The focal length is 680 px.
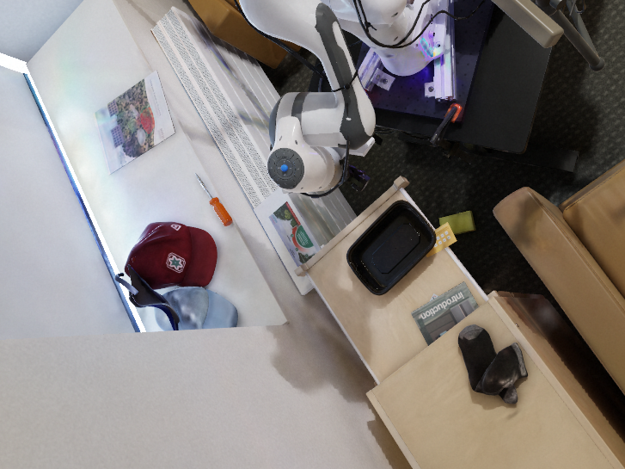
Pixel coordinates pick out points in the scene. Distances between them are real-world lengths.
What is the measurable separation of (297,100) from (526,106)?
2.058 feet

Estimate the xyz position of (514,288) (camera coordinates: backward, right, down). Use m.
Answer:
(-2.236, 0.663, 0.177)

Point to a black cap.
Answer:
(146, 294)

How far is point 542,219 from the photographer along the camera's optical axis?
153.2 cm

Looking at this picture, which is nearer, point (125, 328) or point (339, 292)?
point (339, 292)

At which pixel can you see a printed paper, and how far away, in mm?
[122, 138], 2079 mm

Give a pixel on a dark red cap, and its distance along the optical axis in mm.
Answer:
(192, 259), 1889 mm

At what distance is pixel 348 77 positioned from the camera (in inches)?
43.31

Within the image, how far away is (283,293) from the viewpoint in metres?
1.854

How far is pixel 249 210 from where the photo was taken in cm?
201.9

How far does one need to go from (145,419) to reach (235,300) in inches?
26.44

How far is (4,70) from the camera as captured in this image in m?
2.203

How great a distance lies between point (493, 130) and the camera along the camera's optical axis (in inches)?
61.52

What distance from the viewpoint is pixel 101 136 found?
2.125m

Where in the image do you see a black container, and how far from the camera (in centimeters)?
(410, 235), 168.0 centimeters

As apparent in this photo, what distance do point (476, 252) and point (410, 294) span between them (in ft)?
2.344

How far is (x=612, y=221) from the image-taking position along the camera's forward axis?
1709 mm

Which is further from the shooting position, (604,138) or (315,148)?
(604,138)

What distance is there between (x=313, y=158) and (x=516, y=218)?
618 millimetres

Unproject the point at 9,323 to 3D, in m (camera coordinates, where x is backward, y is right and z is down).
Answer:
(-1.607, -0.704, 0.207)
